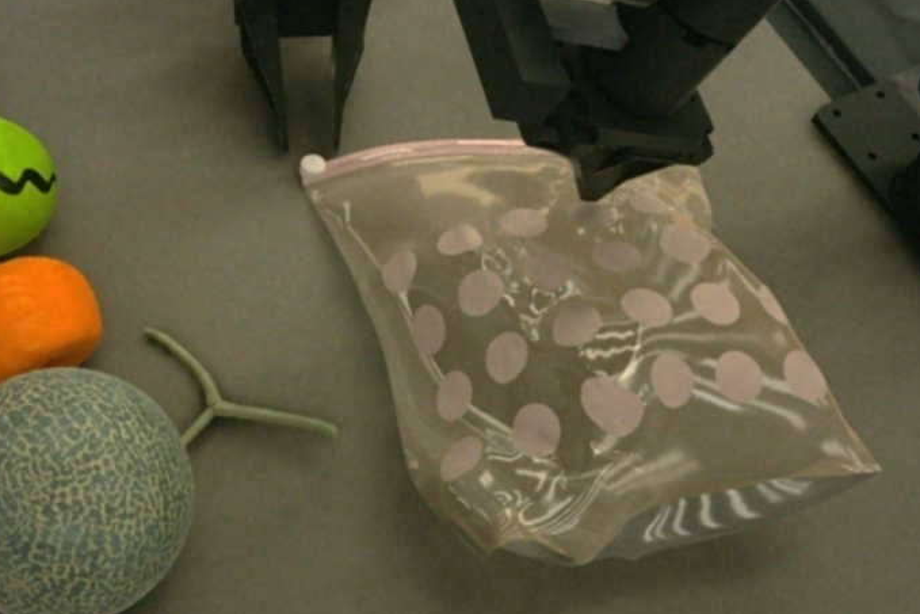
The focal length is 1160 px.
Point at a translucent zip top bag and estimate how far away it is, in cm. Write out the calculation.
Position in the image: (618, 431)
Edges: (393, 392), (741, 264)
Size in the image = sqrt((741 - 393)^2 + (392 - 264)^2) = 371 px
Physical size ≈ 20.1 cm
Distance from the camera = focal length * physical size / size in the image = 1160 * 20.1 / 371 = 62.8 cm
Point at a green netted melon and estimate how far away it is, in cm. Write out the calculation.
Position in the image: (92, 508)
Edges: (40, 370), (183, 543)
Size in the image = sqrt((183 - 40)^2 + (543 - 370)^2) = 224 px
Physical size ≈ 10.8 cm
Distance from the camera = focal length * physical size / size in the image = 1160 * 10.8 / 224 = 55.9 cm
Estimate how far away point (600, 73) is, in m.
0.541
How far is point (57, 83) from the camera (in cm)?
76.6
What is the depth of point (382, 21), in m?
0.822
